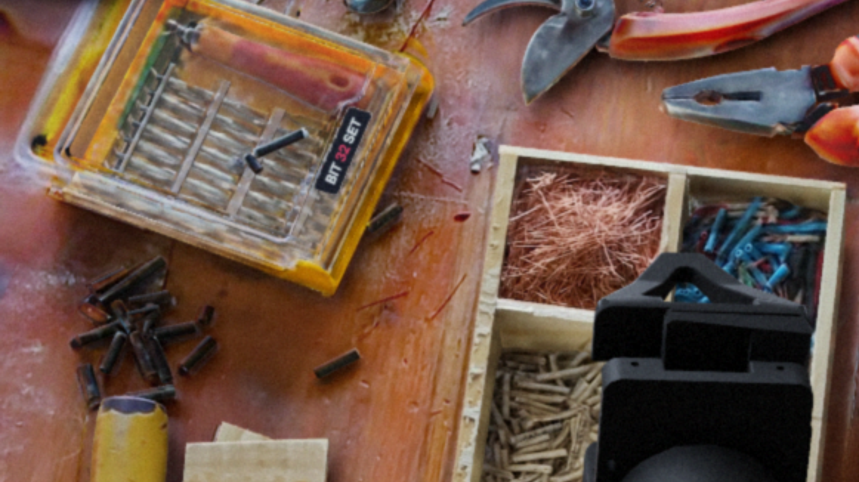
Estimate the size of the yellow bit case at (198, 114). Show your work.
Physical size ≈ 12.5 cm
Endpoints: (92, 75), (387, 183)
Size in pixels = √((387 - 92)² + (183 - 75)²) = 314 px
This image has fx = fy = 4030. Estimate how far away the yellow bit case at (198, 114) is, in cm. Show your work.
Depth = focal length · physical size / size in pixels = 4030 · 12.5 / 314 = 160.4 cm
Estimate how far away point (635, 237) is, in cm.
155.7
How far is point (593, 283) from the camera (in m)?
1.548
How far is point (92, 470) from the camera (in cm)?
156.4
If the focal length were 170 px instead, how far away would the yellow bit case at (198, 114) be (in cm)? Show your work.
Depth = focal length · physical size / size in pixels = 170 · 12.5 / 314 = 6.8 cm
